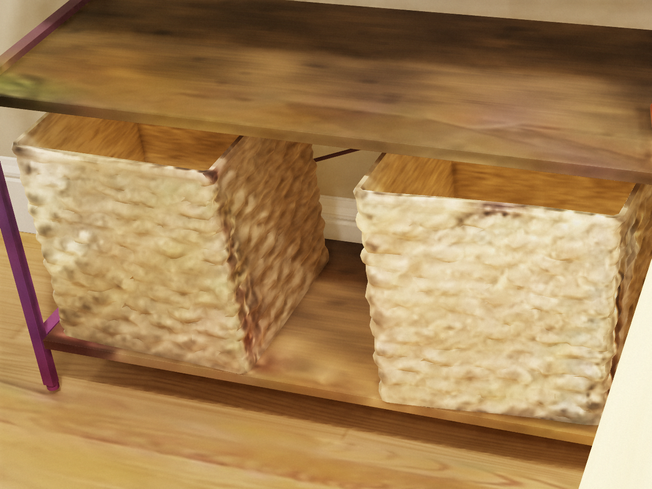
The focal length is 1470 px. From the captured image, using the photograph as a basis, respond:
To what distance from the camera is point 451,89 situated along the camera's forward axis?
5.563 feet

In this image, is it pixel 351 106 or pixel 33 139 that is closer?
pixel 351 106

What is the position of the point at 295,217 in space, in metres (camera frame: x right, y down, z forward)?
(-0.041, -0.037, 1.975)

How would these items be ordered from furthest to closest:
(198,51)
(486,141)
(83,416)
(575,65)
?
(83,416)
(198,51)
(575,65)
(486,141)

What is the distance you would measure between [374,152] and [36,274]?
61.9 centimetres

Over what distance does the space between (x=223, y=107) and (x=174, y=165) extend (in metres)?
0.426

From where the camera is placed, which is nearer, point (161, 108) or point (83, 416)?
point (161, 108)

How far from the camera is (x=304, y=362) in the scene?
190.4cm

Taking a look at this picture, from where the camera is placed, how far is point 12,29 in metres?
2.206

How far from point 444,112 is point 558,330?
28.0 cm

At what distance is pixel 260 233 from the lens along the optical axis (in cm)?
187.5

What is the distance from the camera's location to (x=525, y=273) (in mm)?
1645

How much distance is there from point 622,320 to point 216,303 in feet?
1.655

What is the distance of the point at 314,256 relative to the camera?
2049mm

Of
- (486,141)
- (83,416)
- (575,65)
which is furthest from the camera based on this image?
(83,416)

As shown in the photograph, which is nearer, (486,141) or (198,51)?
(486,141)

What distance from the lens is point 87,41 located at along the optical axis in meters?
1.905

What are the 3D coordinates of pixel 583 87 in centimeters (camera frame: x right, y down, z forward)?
(29.3, -17.9, 166.9)

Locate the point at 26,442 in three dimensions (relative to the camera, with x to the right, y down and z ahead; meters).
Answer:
(-0.405, 0.268, 1.985)

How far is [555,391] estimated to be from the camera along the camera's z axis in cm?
173.0

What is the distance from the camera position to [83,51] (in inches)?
73.98

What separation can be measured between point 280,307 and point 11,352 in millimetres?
458

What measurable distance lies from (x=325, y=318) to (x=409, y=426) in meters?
0.185
